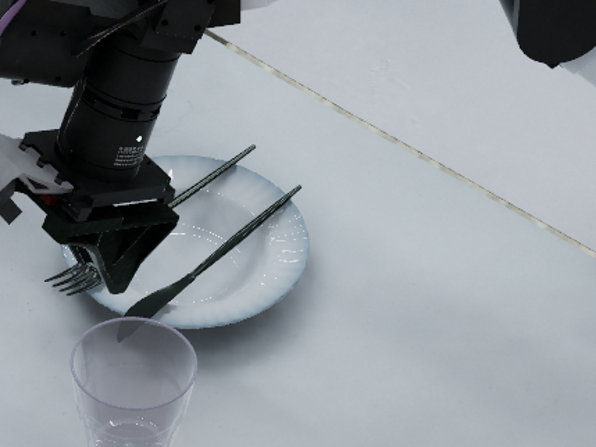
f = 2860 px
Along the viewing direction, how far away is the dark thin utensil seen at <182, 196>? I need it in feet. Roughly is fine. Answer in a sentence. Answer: The range from the camera to the dark thin utensil seen at <182, 196> is 7 feet.
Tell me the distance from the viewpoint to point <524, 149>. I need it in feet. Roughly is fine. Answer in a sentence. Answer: From where the picture was taken, point <524, 149> is about 7 feet away.
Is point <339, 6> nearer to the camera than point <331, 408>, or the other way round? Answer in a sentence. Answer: For point <331, 408> versus point <339, 6>, closer to the camera is point <331, 408>.
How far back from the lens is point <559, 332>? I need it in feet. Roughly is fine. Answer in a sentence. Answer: The distance between the camera and point <559, 332> comes out to 7 feet.
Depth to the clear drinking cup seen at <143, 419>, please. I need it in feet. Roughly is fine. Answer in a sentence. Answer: By my estimate, the clear drinking cup seen at <143, 419> is 6 feet from the camera.
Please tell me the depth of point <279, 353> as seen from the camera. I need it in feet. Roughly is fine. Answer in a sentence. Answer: The estimated depth of point <279, 353> from the camera is 7 feet.
